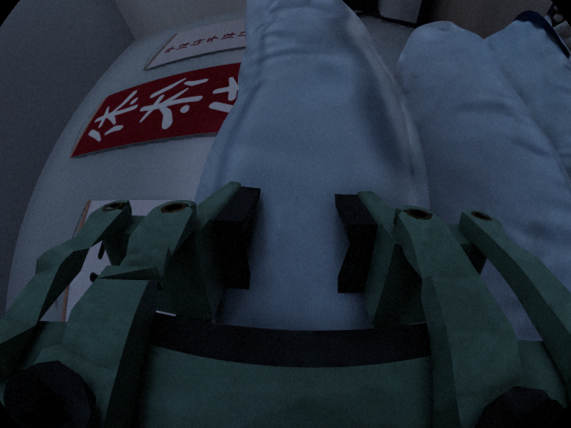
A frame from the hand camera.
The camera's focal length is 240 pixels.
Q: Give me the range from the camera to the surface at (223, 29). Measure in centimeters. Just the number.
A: 128.6
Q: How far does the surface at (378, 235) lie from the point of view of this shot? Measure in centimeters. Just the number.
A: 5.3
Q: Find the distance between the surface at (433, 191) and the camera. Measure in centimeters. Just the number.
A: 19.3
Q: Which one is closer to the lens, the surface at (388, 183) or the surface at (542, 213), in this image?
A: surface at (388, 183)
